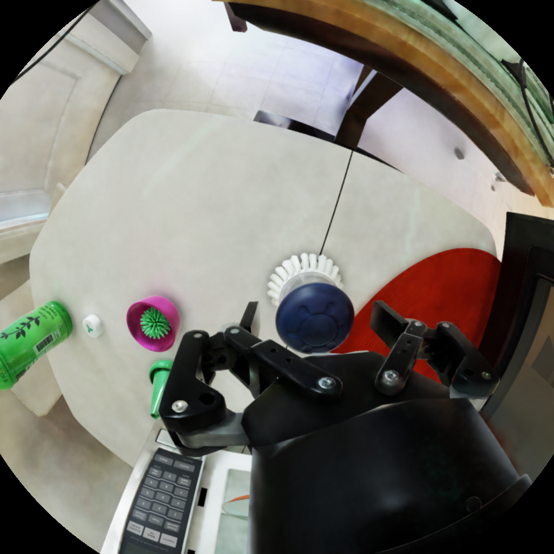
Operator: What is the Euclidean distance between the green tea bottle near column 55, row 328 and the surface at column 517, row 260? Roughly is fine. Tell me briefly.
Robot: Roughly 61 centimeters.
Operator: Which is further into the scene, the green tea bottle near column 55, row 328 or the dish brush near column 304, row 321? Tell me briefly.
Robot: Farther: the green tea bottle
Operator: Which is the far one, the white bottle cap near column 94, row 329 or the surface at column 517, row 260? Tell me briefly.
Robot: The white bottle cap near column 94, row 329 is further away.
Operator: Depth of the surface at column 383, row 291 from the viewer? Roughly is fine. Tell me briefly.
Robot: Somewhere near 22 centimeters.
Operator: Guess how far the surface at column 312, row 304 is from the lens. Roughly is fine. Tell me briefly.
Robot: It's 14 centimeters away.
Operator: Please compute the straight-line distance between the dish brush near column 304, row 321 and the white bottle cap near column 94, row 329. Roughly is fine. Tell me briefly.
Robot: That's roughly 28 centimeters.
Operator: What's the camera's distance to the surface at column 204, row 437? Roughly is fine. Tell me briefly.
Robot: Estimated at 6 centimeters.
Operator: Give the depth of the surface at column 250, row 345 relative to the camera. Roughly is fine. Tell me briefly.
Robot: Close to 10 centimeters.
